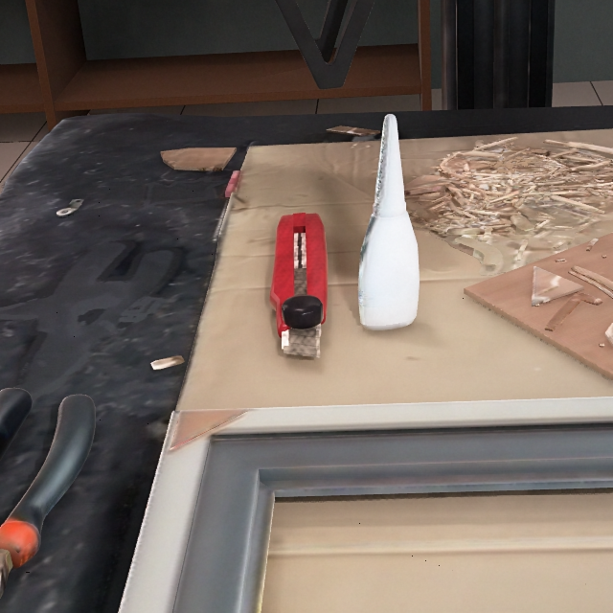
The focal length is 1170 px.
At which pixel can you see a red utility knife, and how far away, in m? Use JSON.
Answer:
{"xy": [297, 334], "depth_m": 0.590}

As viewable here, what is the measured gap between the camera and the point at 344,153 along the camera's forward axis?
837mm

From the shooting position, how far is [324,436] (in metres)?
0.486

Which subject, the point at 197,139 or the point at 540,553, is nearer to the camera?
the point at 540,553

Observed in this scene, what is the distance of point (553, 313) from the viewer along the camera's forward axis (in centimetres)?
59.9

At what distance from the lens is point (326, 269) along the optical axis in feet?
2.123

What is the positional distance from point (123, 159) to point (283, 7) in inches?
10.47

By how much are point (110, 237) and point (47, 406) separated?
0.652ft

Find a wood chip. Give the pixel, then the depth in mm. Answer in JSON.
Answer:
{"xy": [414, 188], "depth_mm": 759}

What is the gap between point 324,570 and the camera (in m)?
0.444

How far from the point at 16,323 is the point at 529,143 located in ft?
1.276

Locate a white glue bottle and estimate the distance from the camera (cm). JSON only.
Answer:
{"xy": [381, 281], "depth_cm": 59.1}

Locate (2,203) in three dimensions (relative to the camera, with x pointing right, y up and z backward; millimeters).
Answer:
(-211, 71, -808)

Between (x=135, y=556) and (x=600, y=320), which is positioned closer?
(x=135, y=556)

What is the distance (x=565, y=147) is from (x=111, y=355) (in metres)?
0.379

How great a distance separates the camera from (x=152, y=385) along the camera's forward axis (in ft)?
1.902

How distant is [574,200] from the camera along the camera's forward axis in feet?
2.373

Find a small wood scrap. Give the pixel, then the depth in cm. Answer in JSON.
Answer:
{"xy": [205, 159], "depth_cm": 84.8}

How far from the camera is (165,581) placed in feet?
1.343

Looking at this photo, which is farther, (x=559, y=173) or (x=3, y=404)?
(x=559, y=173)

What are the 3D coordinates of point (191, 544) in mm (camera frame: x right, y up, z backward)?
(-43, -88, -430)
